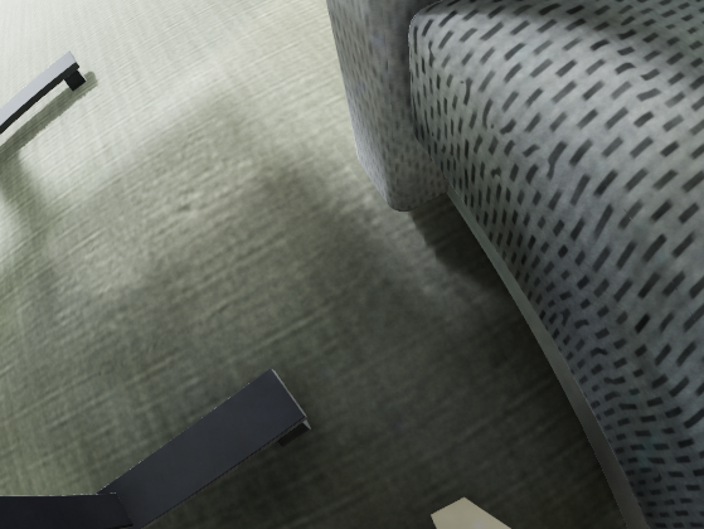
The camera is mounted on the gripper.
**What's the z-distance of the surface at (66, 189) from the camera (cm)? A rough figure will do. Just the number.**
79

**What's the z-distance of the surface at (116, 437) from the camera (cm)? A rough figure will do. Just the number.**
58

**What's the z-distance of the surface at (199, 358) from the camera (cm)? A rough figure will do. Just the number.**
62

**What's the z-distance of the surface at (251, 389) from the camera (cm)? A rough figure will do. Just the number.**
53

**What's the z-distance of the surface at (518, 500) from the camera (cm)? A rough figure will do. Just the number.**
50

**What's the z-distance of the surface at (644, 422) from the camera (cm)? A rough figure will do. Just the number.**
23

